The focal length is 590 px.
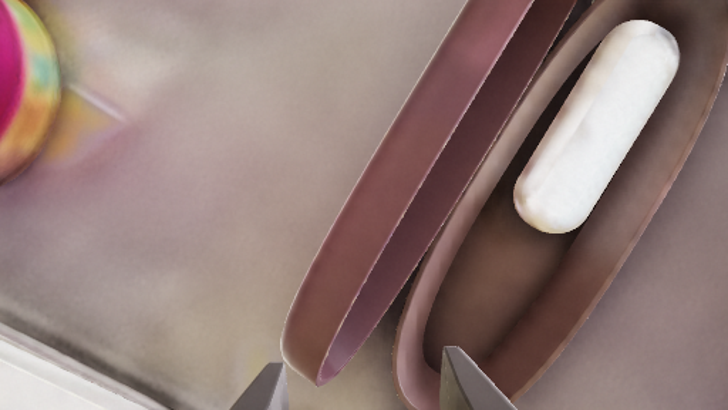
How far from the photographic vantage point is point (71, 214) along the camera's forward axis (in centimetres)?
21.6

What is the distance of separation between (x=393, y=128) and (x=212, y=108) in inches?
3.99

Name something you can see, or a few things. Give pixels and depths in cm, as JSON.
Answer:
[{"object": "white book", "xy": [44, 353], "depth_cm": 20.7}]

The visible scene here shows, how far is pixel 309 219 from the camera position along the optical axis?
0.208 metres

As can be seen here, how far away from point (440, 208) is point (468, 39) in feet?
0.190

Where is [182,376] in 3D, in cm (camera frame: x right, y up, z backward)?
(-6.4, -6.0, -20.9)

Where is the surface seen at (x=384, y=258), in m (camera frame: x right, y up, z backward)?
(0.006, -0.016, -0.173)

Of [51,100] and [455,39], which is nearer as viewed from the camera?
[455,39]

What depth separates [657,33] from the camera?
0.177 m

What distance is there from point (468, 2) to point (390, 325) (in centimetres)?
11.2

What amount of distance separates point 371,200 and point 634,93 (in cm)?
9.7

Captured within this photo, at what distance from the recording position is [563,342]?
0.172 meters

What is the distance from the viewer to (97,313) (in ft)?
0.699

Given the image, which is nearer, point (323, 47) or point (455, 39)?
point (455, 39)

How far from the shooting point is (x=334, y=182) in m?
0.207

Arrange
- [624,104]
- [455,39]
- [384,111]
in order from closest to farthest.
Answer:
[455,39] → [624,104] → [384,111]

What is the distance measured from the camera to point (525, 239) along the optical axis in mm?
197

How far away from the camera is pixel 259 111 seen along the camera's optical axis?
8.31 inches
